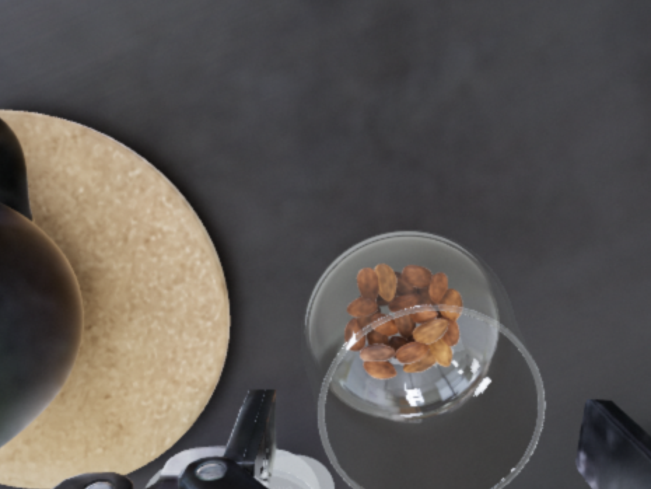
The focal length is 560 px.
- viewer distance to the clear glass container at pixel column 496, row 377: 9.3 inches
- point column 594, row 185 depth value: 10.2 inches
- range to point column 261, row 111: 10.2 inches
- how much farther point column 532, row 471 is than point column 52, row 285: 2.8 inches
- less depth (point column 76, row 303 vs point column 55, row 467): point column 76, row 303
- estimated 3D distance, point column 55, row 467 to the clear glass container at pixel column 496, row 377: 8.6 inches
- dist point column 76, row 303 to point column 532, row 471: 9.3 inches
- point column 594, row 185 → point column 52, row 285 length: 9.3 inches
